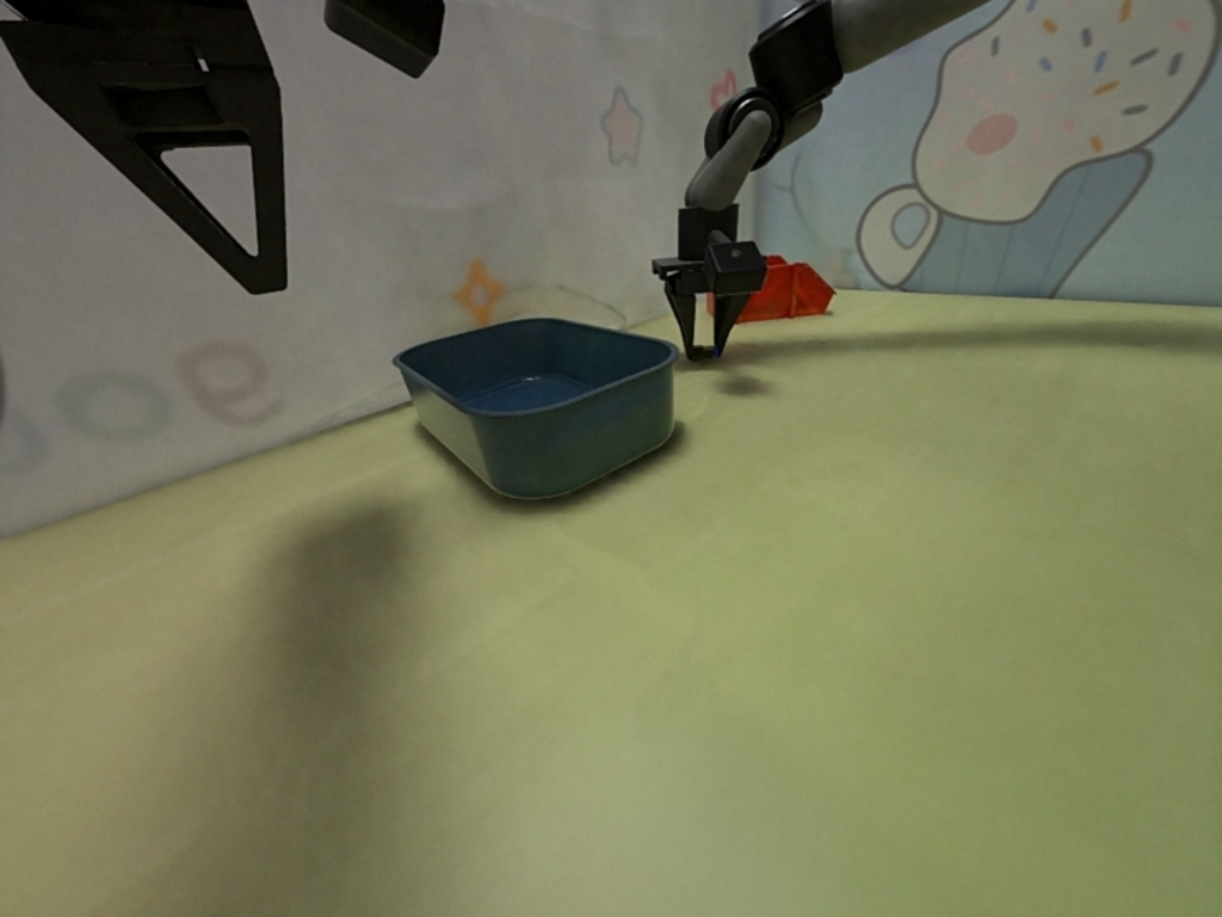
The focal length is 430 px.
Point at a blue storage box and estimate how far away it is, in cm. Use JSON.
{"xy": [600, 395], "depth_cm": 26.1}
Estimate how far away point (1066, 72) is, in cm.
46.3
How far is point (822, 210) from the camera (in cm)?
70.2
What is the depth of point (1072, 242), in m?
0.516
